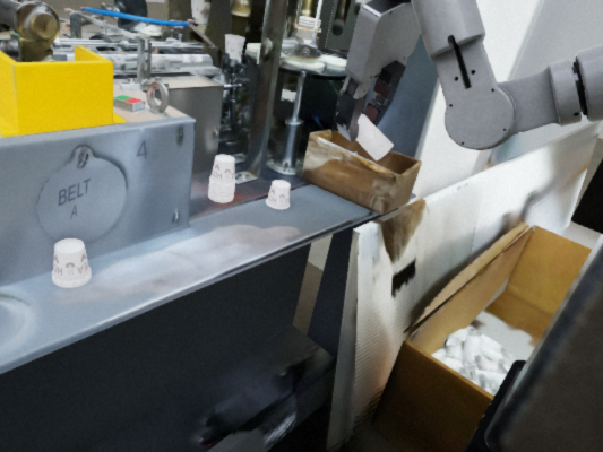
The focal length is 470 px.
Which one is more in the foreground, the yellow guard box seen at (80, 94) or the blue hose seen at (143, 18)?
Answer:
the yellow guard box
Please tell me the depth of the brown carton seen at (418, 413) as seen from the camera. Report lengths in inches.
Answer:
roughly 47.3 inches
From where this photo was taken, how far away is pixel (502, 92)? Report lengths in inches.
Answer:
roughly 23.8 inches
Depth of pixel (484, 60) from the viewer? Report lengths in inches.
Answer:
roughly 23.7 inches
